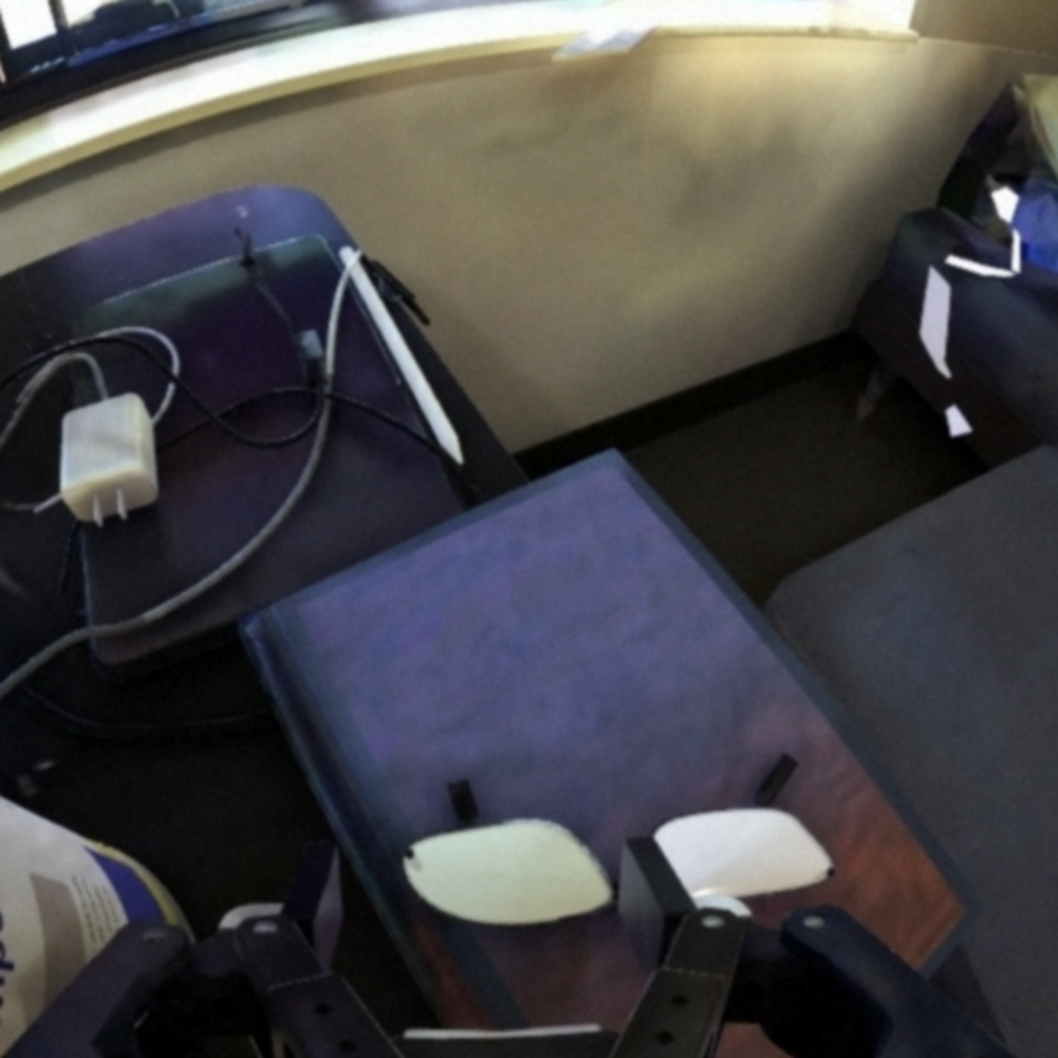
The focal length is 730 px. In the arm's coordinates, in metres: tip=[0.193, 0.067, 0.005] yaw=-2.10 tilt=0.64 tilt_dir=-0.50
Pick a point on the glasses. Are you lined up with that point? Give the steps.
Glasses: pixel (456, 876)
Going straight down, the gripper lands at: (480, 881)
Gap right in the image ~ -0.006 m
Gap up in the image ~ 0.002 m
Image right, in the arm's axes = (cos(yaw), sin(yaw)) = (cos(-2.10), sin(-2.10)) = (-0.505, -0.863)
Image up, in the arm's axes = (-sin(yaw), cos(yaw)) = (0.863, -0.505)
Move = gap right * image right + gap up * image up = -0.006 * (-0.505, -0.863) + 0.002 * (0.863, -0.505) = (0.005, 0.004) m
Goal = tip + move = (0.193, 0.067) + (0.005, 0.004) = (0.198, 0.071) m
Length of the move = sqrt(0.005**2 + 0.004**2) = 0.006 m
Lined up (within 0.02 m)? 0.006 < 0.02, so yes
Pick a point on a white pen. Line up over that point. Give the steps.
White pen: pixel (448, 434)
Going straight down, the gripper lands at: (480, 881)
Gap right in the image ~ -0.009 m
Gap up in the image ~ 0.217 m
Image right, in the arm's axes = (cos(yaw), sin(yaw)) = (cos(-2.10), sin(-2.10)) = (-0.505, -0.863)
Image up, in the arm's axes = (-sin(yaw), cos(yaw)) = (0.863, -0.505)
Move = gap right * image right + gap up * image up = -0.009 * (-0.505, -0.863) + 0.217 * (0.863, -0.505) = (0.192, -0.102) m
Goal = tip + move = (0.193, 0.067) + (0.192, -0.102) = (0.385, -0.035) m
Length of the move = sqrt(0.192**2 + (-0.102)**2) = 0.217 m
Lined up before the move (within 0.02 m)? 0.217 >= 0.02, so no
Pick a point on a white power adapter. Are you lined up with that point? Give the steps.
White power adapter: pixel (103, 442)
Going straight down, the gripper lands at: (480, 881)
Gap right in the image ~ -0.169 m
Gap up in the image ~ 0.186 m
Image right, in the arm's axes = (cos(yaw), sin(yaw)) = (cos(-2.10), sin(-2.10)) = (-0.505, -0.863)
Image up, in the arm's axes = (-sin(yaw), cos(yaw)) = (0.863, -0.505)
Move = gap right * image right + gap up * image up = -0.169 * (-0.505, -0.863) + 0.186 * (0.863, -0.505) = (0.246, 0.052) m
Goal = tip + move = (0.193, 0.067) + (0.246, 0.052) = (0.439, 0.119) m
Length of the move = sqrt(0.246**2 + 0.052**2) = 0.251 m
Lined up (within 0.02 m)? 0.251 >= 0.02, so no
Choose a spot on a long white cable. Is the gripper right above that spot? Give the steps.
Long white cable: pixel (49, 653)
Going straight down, the gripper lands at: (480, 881)
Gap right in the image ~ -0.172 m
Gap up in the image ~ 0.084 m
Image right, in the arm's axes = (cos(yaw), sin(yaw)) = (cos(-2.10), sin(-2.10)) = (-0.505, -0.863)
Image up, in the arm's axes = (-sin(yaw), cos(yaw)) = (0.863, -0.505)
Move = gap right * image right + gap up * image up = -0.172 * (-0.505, -0.863) + 0.084 * (0.863, -0.505) = (0.159, 0.106) m
Goal = tip + move = (0.193, 0.067) + (0.159, 0.106) = (0.352, 0.173) m
Length of the move = sqrt(0.159**2 + 0.106**2) = 0.191 m
Lined up (within 0.02 m)? 0.191 >= 0.02, so no
